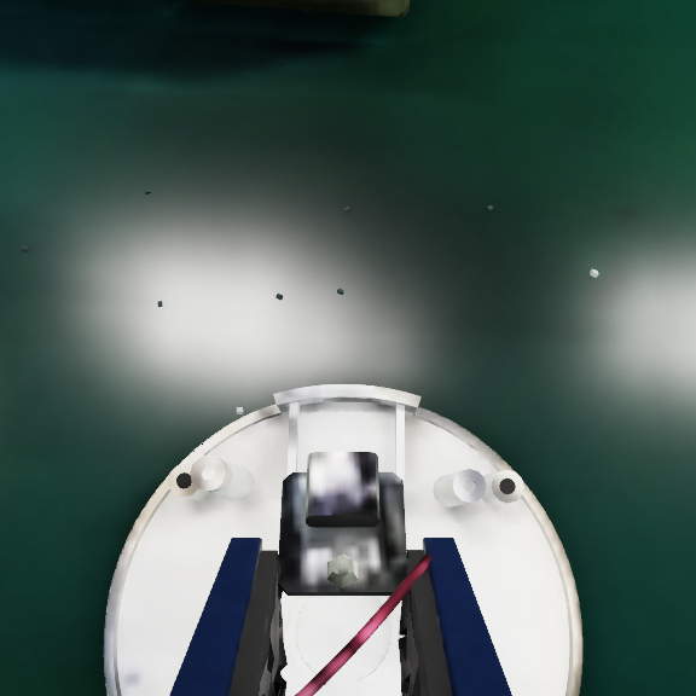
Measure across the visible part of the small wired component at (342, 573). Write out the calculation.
Physical size ≈ 1.6 cm
Endpoints: (280, 573), (422, 573)
Size in pixels = 422 − 280 = 142 px
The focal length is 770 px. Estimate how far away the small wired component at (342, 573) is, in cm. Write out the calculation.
Distance from the camera = focal length × physical size ÷ size in pixels = 770 × 1.6 ÷ 142 = 8.7 cm
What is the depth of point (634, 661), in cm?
13.8
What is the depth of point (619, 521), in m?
0.14
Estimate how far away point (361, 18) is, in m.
0.17
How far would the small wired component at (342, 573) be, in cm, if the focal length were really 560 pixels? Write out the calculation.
Distance from the camera = focal length × physical size ÷ size in pixels = 560 × 1.6 ÷ 142 = 6.3 cm
